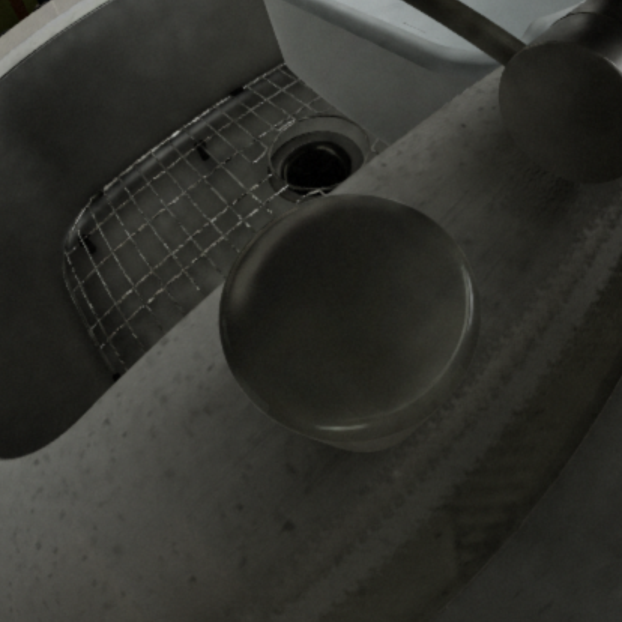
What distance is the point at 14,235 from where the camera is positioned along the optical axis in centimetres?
38.1

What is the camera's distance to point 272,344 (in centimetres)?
6.1

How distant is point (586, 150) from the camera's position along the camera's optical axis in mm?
84

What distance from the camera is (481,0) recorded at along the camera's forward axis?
409mm

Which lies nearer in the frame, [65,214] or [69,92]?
[69,92]

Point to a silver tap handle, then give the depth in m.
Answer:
[571,81], 0.072 m

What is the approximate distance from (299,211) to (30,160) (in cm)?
48.6

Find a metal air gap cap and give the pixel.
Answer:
(380, 316)

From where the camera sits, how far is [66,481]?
0.126 metres

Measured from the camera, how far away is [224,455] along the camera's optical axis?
0.122 metres

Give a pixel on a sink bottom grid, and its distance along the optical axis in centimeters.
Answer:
(238, 90), 50.4 centimeters

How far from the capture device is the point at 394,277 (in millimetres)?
61

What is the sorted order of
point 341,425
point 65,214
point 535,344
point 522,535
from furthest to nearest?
1. point 65,214
2. point 535,344
3. point 522,535
4. point 341,425

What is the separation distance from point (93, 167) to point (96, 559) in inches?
18.73

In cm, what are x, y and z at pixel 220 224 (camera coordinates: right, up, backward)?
(-10.7, 9.6, -45.8)

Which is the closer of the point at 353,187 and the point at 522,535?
the point at 522,535

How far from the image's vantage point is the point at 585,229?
0.128 metres

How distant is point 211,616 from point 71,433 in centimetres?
7.9

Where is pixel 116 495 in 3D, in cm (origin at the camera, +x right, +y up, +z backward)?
(-6.9, -6.4, -12.2)
